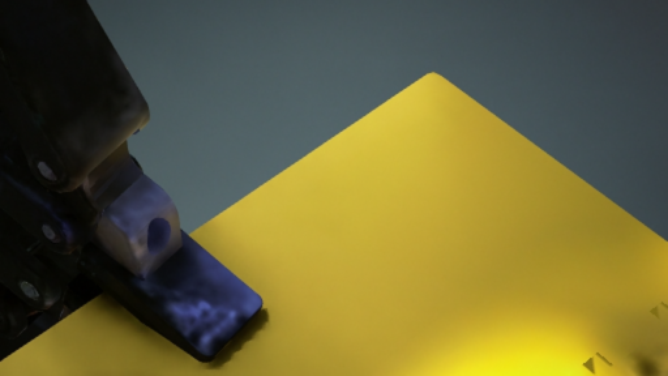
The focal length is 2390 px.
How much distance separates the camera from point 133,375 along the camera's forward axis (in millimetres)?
517

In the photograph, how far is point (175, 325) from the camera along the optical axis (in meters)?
0.521

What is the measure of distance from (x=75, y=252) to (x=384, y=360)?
0.077 metres

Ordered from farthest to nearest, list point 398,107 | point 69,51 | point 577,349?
1. point 398,107
2. point 577,349
3. point 69,51

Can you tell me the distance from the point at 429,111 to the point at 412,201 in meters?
0.032

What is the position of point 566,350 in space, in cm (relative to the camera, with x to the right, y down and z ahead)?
(5.3, 3.7, 54.1)

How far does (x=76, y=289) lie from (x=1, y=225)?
23mm

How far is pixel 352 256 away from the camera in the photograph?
54.8 centimetres

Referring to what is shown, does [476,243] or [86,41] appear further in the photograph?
[476,243]

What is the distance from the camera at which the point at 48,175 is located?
0.510 metres

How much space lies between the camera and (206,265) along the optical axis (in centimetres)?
53.3

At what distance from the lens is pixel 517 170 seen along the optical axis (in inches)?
22.71

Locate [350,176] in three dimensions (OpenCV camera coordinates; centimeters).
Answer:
(0.4, -0.3, 56.6)

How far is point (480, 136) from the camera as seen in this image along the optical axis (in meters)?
0.582

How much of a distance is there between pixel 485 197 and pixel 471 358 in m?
0.049

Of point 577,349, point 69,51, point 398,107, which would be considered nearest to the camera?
point 69,51

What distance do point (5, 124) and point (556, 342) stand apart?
0.436 feet

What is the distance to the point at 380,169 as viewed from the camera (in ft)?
1.867

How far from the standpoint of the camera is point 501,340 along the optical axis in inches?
21.23

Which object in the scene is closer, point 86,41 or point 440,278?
point 86,41

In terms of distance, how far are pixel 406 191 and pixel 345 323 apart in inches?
1.73

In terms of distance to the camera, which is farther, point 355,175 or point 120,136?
point 355,175

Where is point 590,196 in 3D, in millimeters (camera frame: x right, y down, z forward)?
(62, 2, 578)
